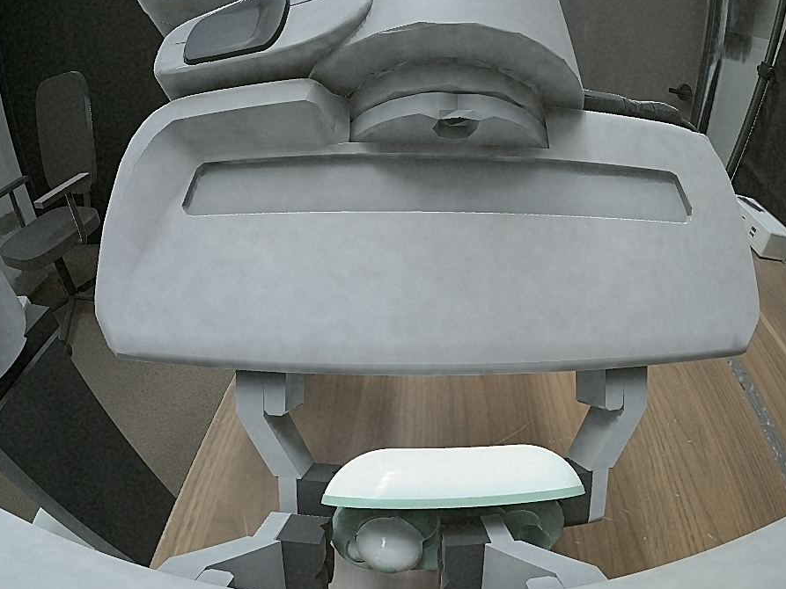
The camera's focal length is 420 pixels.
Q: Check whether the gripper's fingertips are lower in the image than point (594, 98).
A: Yes.
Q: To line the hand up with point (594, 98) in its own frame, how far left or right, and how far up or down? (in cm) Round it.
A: Shift 7 centimetres right and 13 centimetres up.
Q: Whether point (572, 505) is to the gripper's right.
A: yes
